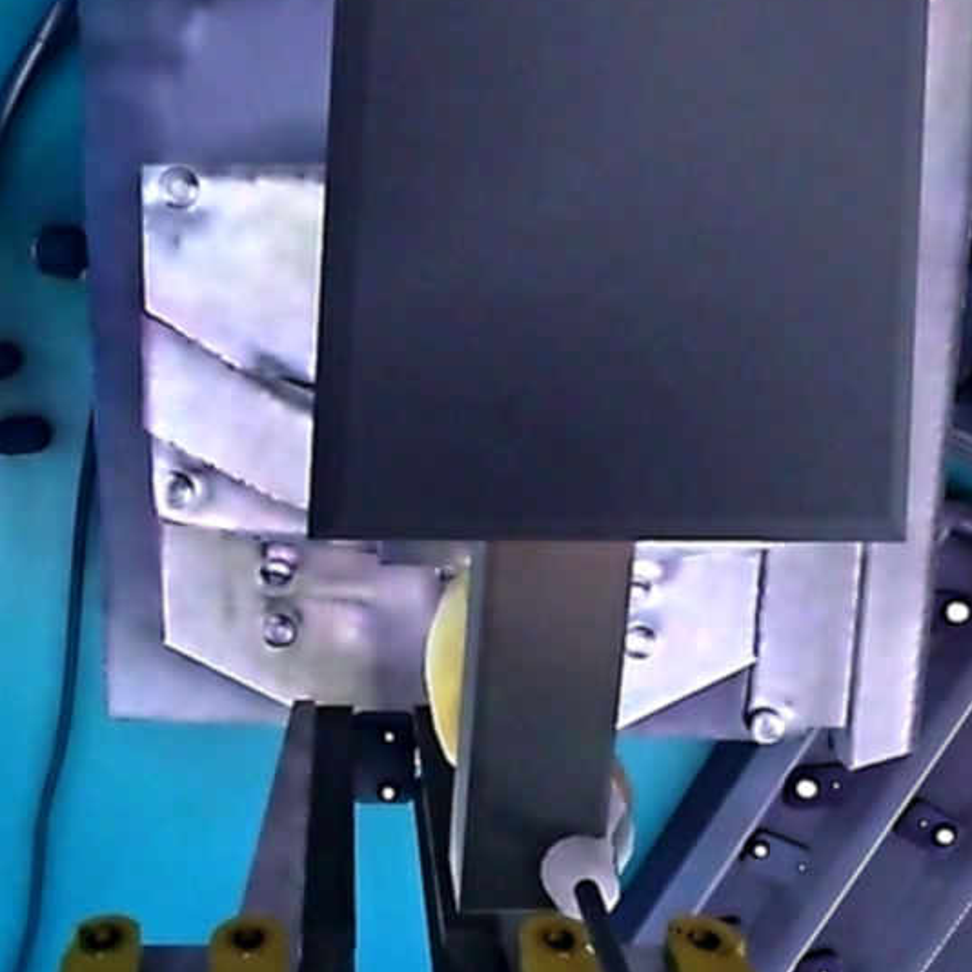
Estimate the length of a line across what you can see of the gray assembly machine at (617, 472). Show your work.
Physical size ≈ 17.8 cm
Edge pixels: (94, 418), (942, 507)
Size in the image = √((942 − 94)² + (507 − 418)²) = 853 px
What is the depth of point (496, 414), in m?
0.059
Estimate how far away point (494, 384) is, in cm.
5.9
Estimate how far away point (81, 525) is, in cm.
30.1
